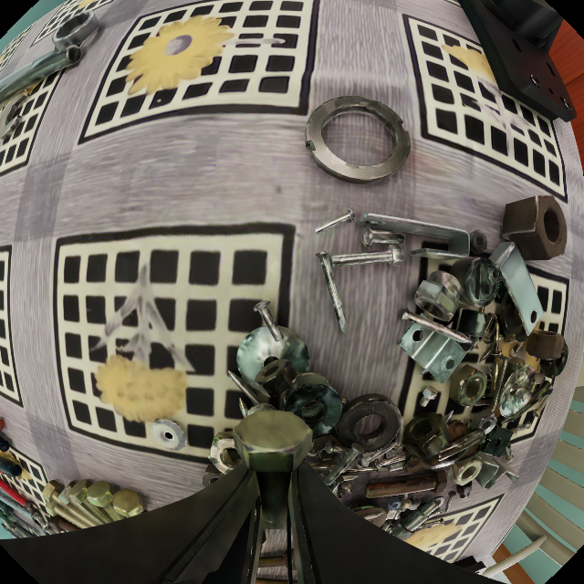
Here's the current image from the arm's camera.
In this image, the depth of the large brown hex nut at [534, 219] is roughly 3.3 in.
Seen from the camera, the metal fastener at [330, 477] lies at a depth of 4.0 in.
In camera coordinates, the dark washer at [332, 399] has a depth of 4.2 in.
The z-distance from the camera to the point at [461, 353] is 4.0 in.
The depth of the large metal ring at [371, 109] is 3.9 in.
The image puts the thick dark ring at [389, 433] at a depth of 4.3 in.
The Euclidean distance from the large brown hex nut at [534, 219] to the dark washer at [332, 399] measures 5.0 in.
